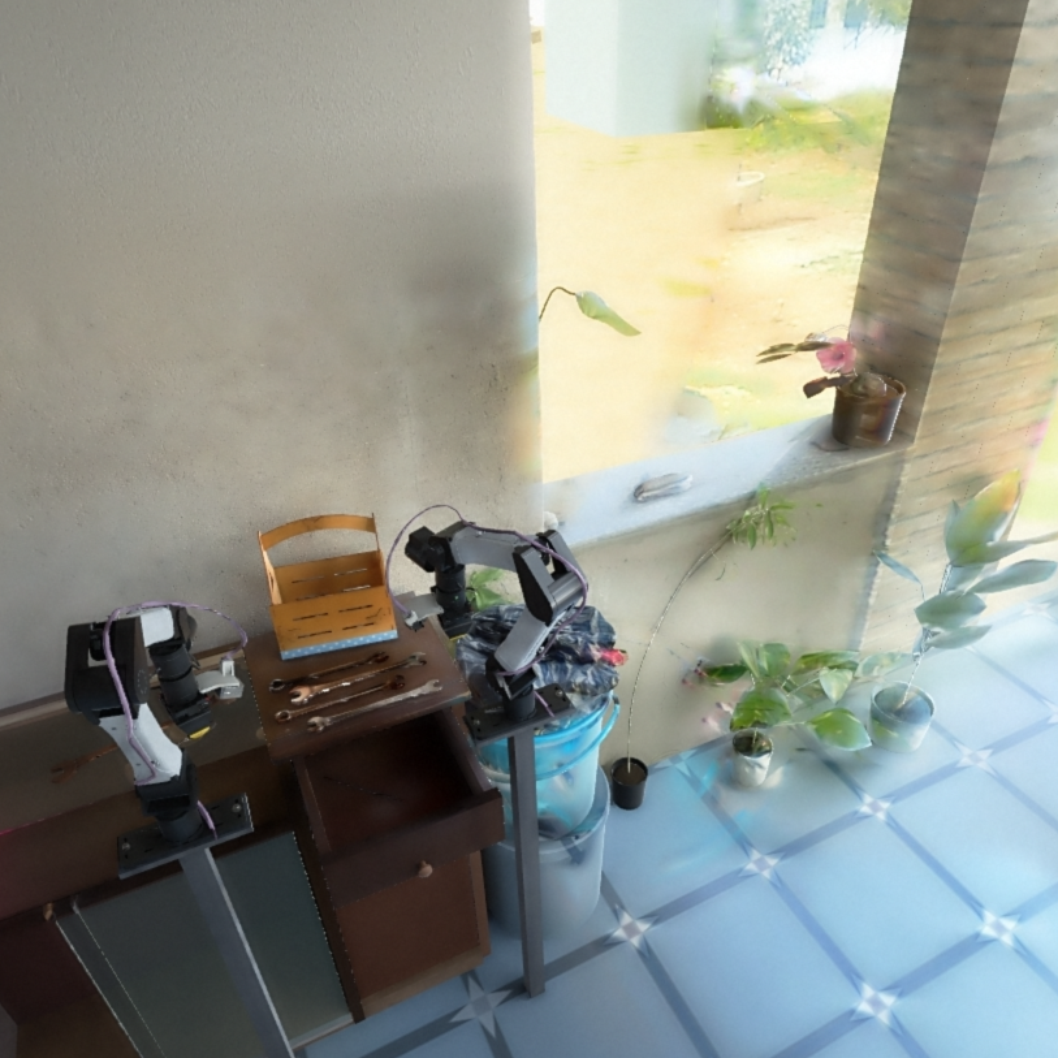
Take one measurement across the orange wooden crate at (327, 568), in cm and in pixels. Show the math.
Real size ≈ 29.8 cm
Edges: (313, 516), (338, 649)
Size in pixels = √((338 - 313)² + (649 - 516)²) = 135 px
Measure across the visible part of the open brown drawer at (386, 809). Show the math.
Real size ≈ 32.5 cm
Edges: (313, 834), (486, 775)
Size in pixels = √((486 - 313)² + (834 - 775)²) = 183 px
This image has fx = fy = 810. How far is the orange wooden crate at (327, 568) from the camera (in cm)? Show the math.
Depth = focal length × real size / size in pixels = 810 × 29.8 / 135 = 178.8 cm
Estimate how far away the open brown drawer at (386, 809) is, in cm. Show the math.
Depth = focal length × real size / size in pixels = 810 × 32.5 / 183 = 143.9 cm
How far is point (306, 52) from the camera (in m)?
1.33
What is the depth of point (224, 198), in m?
1.39
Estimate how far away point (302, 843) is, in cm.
169.3
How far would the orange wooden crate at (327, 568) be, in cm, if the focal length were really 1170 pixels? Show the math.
Depth = focal length × real size / size in pixels = 1170 × 29.8 / 135 = 258.3 cm
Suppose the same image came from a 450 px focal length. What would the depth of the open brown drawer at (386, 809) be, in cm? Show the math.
Depth = focal length × real size / size in pixels = 450 × 32.5 / 183 = 79.9 cm
